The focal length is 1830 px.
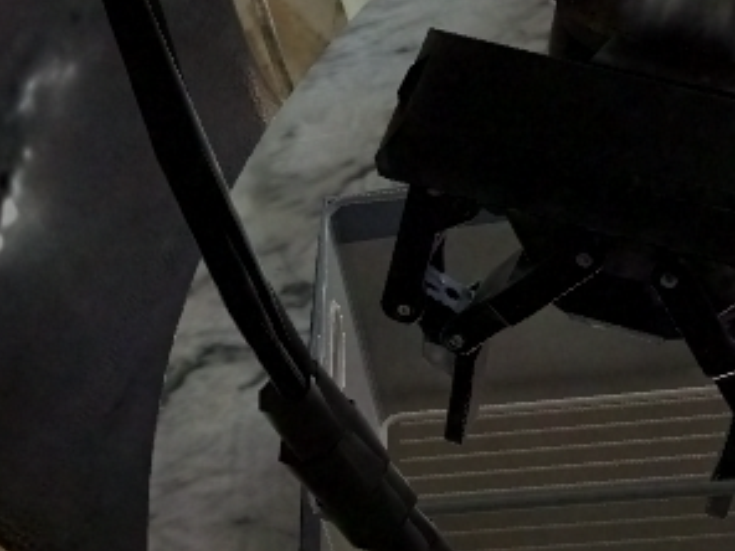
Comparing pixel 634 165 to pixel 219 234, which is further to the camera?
pixel 634 165

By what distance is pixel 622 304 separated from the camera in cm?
57.0

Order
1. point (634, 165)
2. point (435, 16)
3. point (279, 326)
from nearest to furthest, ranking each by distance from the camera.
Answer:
point (279, 326)
point (634, 165)
point (435, 16)

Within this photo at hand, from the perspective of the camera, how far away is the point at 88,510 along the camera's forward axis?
1.13 metres

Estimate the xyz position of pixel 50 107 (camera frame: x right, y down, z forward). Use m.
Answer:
(-0.204, -0.108, 1.176)

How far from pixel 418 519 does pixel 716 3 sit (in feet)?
0.87

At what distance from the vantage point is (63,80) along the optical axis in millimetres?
1181

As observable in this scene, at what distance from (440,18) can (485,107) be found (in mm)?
498

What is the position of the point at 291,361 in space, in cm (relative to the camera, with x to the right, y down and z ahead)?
(-0.9, 1.0, 22.3)

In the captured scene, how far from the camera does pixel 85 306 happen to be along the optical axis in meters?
1.20

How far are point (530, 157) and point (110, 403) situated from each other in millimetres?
766

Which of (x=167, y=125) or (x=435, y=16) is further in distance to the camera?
(x=435, y=16)

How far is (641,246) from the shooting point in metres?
0.56

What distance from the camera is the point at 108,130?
1216 millimetres

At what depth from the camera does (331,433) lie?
228 millimetres

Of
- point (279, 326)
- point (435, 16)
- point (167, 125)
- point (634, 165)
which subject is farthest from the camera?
point (435, 16)

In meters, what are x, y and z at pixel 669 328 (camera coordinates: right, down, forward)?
(0.093, 0.017, 0.569)

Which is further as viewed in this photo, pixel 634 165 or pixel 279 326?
pixel 634 165

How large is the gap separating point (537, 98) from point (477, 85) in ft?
0.05

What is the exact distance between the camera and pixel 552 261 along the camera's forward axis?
56.2cm

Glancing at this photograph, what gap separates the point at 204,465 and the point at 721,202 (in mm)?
369

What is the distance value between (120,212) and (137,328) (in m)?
0.08

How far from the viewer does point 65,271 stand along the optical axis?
3.914 ft
